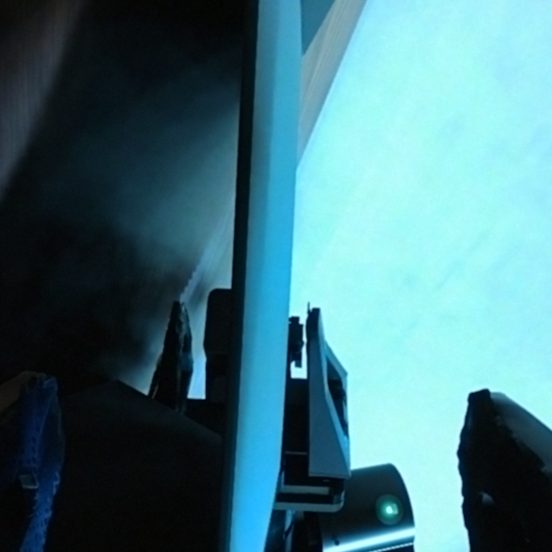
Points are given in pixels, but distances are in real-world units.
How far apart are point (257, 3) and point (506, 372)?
0.50 meters

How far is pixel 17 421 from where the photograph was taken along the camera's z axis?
3.18 inches

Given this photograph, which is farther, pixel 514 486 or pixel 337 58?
pixel 337 58

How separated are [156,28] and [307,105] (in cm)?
24.7

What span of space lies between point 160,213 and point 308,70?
0.15 m

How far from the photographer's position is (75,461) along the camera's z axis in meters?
0.18

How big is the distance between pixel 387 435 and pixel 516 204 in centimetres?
31.8

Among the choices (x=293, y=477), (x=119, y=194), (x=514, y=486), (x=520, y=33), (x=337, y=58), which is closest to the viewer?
(x=514, y=486)

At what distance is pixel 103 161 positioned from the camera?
0.16 m

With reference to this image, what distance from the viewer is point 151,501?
17.8cm

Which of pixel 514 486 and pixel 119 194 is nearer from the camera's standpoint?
pixel 514 486

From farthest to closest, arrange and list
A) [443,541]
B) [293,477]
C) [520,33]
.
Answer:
[443,541], [520,33], [293,477]

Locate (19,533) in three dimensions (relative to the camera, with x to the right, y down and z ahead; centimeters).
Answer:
(-3.3, 3.3, 8.3)

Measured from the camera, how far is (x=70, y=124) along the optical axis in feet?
0.45

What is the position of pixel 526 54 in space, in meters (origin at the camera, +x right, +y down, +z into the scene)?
(0.142, -0.125, 0.373)

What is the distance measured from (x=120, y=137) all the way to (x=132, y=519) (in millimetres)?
94

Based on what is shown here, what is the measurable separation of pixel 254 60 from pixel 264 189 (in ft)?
0.09

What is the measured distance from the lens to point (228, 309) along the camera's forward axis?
387 millimetres

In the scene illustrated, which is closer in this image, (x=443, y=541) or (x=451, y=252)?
(x=451, y=252)

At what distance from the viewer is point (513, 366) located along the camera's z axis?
1.744ft

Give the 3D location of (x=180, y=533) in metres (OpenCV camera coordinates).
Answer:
(-0.025, 0.066, 0.167)

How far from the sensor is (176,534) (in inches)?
6.52

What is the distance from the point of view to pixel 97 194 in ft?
0.55
